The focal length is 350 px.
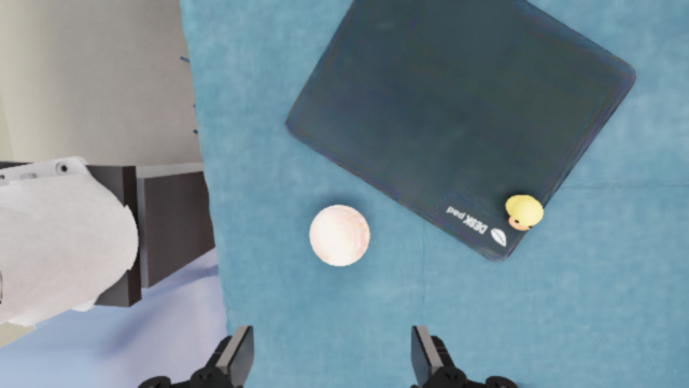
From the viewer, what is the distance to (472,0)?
36.4 centimetres

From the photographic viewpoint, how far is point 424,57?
0.375 meters

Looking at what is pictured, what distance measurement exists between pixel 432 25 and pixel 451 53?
0.118 ft

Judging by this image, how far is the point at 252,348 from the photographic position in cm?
18.6

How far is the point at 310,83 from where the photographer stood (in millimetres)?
388

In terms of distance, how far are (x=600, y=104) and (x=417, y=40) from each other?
0.670ft

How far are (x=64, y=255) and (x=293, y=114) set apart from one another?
0.867 ft

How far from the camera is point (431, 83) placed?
377 mm

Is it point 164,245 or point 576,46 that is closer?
point 576,46

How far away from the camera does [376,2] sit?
372 millimetres

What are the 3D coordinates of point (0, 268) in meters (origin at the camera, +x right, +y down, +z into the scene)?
(-0.274, 0.060, 0.276)

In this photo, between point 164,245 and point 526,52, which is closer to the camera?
point 526,52

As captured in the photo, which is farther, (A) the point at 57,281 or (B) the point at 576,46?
(B) the point at 576,46

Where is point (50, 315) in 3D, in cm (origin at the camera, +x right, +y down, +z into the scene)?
(-30.7, 12.6, 36.2)

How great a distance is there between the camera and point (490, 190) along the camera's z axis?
0.386 metres

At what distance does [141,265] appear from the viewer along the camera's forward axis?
43.7cm

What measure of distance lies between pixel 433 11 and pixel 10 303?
0.475 meters
